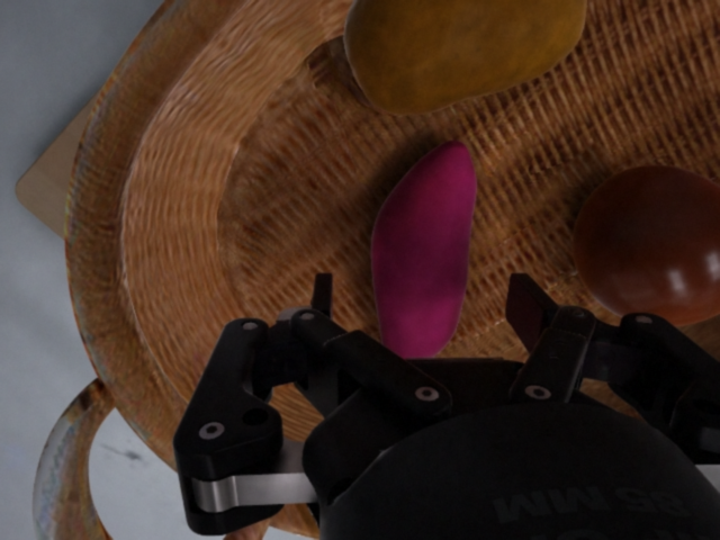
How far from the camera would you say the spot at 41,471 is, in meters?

0.170 meters.

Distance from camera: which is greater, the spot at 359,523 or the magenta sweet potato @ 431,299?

Probably the magenta sweet potato @ 431,299.

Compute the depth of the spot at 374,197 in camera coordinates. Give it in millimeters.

The spot at 374,197 sits about 230 millimeters away.

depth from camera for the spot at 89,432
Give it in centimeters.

Approximately 18.2 centimeters.

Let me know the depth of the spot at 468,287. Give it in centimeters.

Estimated at 25.0 centimeters.

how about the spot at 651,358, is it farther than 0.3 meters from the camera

No

